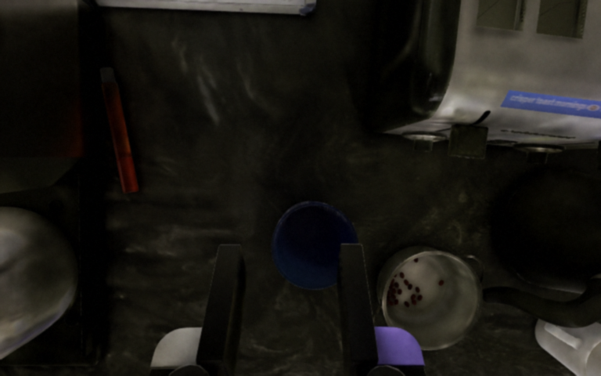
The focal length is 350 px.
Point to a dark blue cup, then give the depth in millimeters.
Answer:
[312, 261], 408 millimeters

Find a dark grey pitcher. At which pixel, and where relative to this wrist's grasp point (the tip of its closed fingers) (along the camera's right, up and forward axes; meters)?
(541, 215), offset (0.285, -0.007, 0.282)

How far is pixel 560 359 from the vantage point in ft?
1.44

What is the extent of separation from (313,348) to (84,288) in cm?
29.6

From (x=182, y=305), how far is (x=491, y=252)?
42.0 cm

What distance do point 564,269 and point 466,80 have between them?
0.873 feet

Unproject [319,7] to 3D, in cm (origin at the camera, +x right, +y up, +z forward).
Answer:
(2.4, 22.7, 43.4)

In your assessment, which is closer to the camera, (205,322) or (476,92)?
(205,322)

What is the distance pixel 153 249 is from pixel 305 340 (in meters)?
0.23

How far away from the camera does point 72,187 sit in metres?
0.42

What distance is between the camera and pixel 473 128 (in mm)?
299

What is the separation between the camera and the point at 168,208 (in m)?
0.44

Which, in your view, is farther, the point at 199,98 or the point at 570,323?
the point at 199,98

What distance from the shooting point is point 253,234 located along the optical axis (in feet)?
1.48

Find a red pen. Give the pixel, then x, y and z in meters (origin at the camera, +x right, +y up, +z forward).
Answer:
(117, 136), at (-0.221, 0.062, 0.417)

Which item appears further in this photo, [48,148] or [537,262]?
[537,262]

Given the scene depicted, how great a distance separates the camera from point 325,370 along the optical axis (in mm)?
471

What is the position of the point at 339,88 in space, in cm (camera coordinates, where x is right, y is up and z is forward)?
(5.0, 12.7, 44.3)

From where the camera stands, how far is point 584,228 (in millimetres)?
358

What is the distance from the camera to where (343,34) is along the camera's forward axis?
0.44 metres
